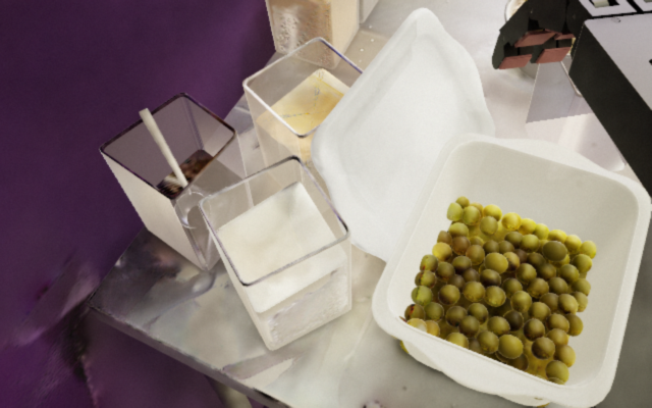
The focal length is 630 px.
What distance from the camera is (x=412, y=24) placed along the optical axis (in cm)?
60.3

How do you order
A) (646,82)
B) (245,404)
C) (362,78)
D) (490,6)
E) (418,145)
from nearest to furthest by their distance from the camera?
(646,82)
(362,78)
(418,145)
(490,6)
(245,404)

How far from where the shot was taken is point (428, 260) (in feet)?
1.864

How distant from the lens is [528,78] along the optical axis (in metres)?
0.765

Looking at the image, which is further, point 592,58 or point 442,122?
point 442,122

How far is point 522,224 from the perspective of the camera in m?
0.619

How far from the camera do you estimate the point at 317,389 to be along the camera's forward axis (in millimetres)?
559

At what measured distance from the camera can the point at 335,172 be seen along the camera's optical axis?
1.760ft

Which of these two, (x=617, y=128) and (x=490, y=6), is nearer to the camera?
(x=617, y=128)

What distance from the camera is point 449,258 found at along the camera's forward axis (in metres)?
0.592

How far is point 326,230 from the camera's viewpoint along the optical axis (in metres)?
0.543

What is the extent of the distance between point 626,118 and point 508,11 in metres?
0.439

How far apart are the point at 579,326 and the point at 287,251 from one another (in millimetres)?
259

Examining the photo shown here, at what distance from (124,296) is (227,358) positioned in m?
0.129

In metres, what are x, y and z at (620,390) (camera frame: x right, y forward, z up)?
(0.453, 0.962, -0.286)

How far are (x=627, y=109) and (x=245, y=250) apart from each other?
1.078 feet

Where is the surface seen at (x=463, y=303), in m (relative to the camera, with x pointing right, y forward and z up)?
(0.129, 0.589, -0.093)
